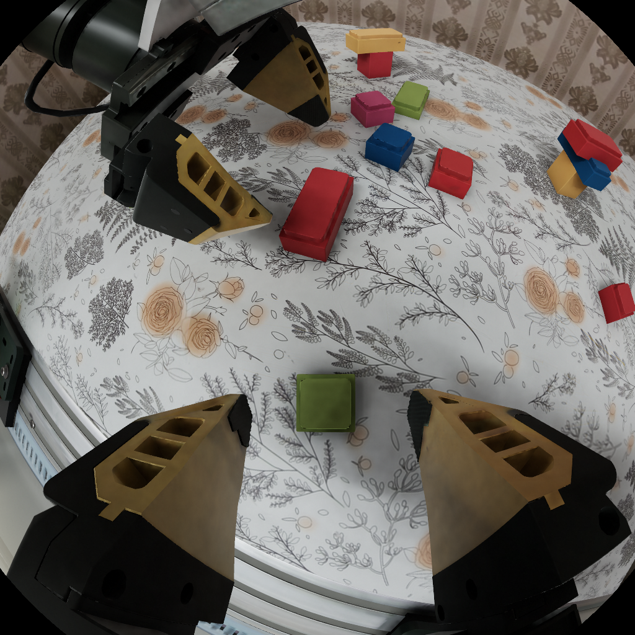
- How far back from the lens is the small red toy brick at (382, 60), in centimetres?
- About 22.4 cm from the camera.
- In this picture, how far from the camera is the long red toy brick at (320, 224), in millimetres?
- 166 mm, roughly.
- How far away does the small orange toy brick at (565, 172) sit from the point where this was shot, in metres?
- Its depth is about 0.171 m.
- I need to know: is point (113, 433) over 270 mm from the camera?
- no
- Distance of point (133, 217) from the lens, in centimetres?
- Point (133, 217) sits about 11.5 cm away.
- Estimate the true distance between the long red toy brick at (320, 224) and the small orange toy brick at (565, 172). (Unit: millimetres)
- It comes to 260 mm.
